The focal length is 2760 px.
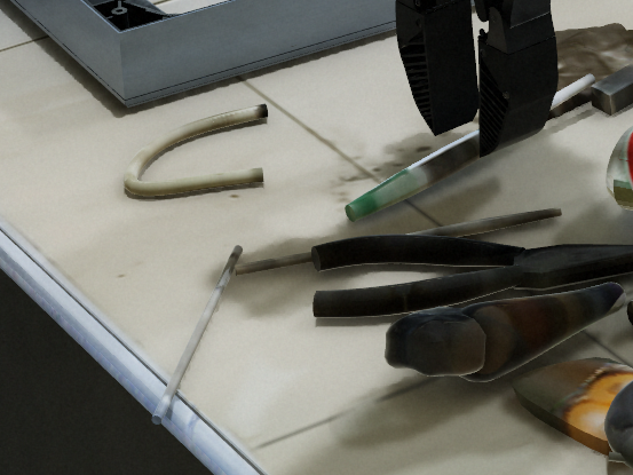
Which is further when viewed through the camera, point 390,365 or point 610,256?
point 610,256

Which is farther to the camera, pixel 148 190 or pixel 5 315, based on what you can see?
pixel 5 315

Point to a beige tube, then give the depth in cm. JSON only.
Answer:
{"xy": [133, 176], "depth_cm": 128.4}

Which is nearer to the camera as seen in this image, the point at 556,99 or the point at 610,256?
the point at 610,256

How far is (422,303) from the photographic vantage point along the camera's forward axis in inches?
46.00

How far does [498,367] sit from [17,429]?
417 mm

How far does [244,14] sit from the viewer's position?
1.363 meters

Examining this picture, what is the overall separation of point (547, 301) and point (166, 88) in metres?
0.310

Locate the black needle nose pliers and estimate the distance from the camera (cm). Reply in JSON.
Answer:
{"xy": [572, 264], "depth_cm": 118.1}

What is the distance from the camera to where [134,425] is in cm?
129.1

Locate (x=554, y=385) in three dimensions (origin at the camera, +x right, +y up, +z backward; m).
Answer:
(0.095, -0.059, -1.106)

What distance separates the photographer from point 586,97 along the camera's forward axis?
1330 millimetres

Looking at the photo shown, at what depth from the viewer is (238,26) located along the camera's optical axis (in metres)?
1.365

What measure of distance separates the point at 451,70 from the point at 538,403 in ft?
0.761

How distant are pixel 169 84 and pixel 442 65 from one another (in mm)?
158

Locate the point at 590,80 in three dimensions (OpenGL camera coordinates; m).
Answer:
(0.130, 0.075, -1.314)

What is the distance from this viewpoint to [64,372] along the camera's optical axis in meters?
1.357

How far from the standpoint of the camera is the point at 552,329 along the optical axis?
3.673 feet

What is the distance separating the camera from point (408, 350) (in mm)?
1098
